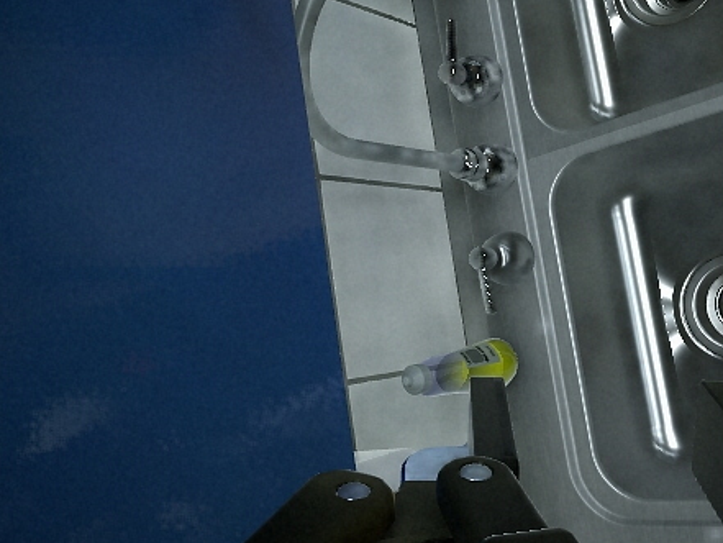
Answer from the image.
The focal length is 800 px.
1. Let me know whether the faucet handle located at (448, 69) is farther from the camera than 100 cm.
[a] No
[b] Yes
[a]
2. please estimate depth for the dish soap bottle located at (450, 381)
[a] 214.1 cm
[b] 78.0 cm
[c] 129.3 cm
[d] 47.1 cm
[b]
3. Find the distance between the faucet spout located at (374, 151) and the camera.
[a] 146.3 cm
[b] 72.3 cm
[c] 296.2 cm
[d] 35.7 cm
[b]
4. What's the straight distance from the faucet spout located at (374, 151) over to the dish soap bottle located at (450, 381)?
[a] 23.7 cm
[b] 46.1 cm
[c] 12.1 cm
[a]
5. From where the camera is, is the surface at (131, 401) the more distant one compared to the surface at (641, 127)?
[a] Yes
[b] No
[b]
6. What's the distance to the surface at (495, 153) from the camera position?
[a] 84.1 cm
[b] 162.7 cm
[a]
